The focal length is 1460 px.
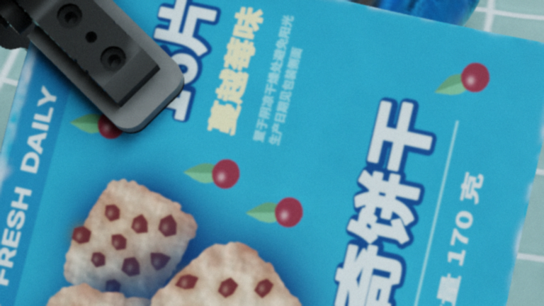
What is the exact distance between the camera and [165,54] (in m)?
0.371

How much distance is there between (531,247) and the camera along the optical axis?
54.9 cm

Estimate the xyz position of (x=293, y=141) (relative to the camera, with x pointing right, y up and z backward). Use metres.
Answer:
(0.005, 0.003, -0.370)

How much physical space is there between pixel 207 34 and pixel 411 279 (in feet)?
0.269

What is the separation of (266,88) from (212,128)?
0.017 m

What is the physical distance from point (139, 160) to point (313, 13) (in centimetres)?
5.8

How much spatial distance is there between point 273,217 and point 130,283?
0.040m

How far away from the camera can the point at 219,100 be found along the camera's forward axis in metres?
0.374

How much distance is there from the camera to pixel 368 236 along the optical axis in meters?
0.364

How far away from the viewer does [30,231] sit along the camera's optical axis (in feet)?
1.226

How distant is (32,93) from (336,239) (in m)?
0.088

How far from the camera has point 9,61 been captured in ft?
2.004

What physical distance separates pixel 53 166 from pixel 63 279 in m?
0.029

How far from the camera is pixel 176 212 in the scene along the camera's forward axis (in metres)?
0.371

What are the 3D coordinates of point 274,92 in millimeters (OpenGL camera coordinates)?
(1, 15, -373)

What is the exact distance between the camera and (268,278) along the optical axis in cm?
36.5

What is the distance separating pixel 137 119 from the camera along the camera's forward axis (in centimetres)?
36.8

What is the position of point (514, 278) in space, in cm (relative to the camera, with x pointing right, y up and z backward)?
(8.9, -4.6, -53.7)
